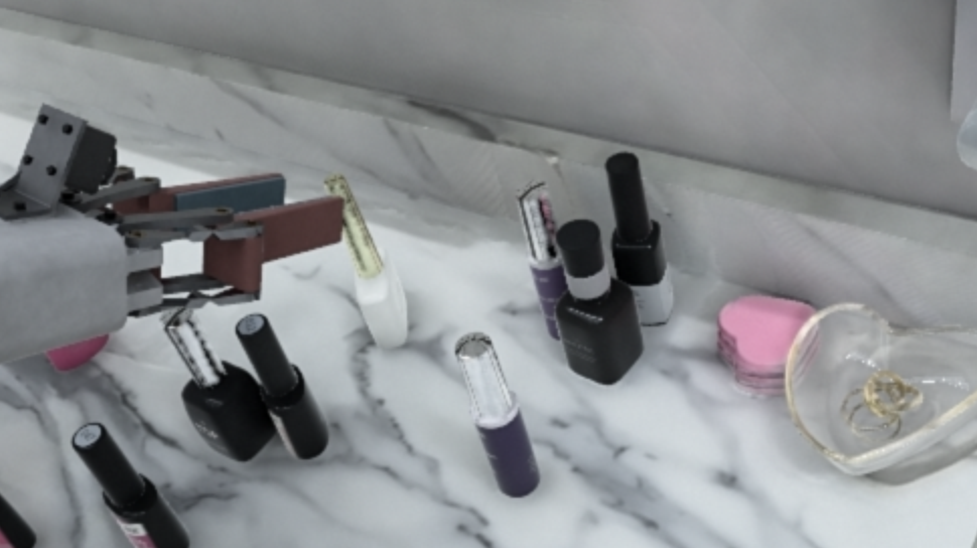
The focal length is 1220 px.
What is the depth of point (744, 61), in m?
0.521
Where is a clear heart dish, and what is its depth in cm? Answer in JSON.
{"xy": [941, 361], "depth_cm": 51.8}
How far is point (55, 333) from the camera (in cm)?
42.2
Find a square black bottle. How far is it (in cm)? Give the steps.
Position in the image: (595, 331)
Edges: (562, 342), (640, 323)
Apparent span = √((640 - 562)² + (342 - 323)²) = 80 px
True span ≈ 3.7 cm
Depth = focal length × true span / apparent span = 1220 × 3.7 / 80 = 56.4 cm
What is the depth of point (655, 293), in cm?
56.6
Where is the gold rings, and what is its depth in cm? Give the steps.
Position in the image: (901, 405)
Edges: (856, 389), (900, 422)
Apparent span = √((900 - 856)² + (422 - 389)²) = 55 px
True span ≈ 2.4 cm
Depth = focal length × true span / apparent span = 1220 × 2.4 / 55 = 53.2 cm
